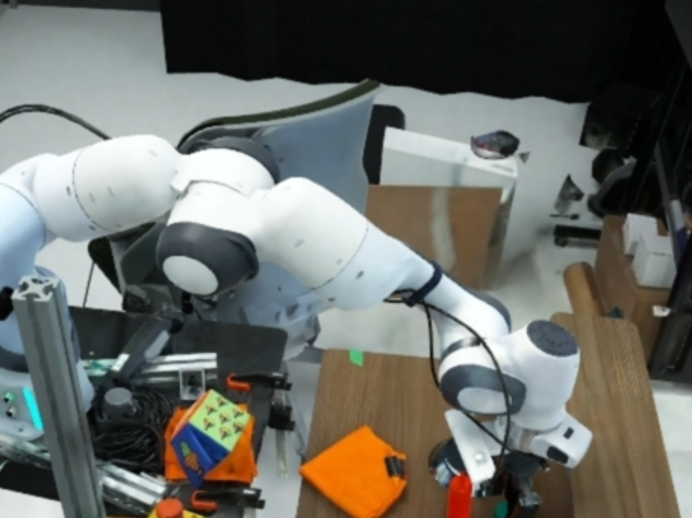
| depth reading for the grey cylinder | 1.5 metres |
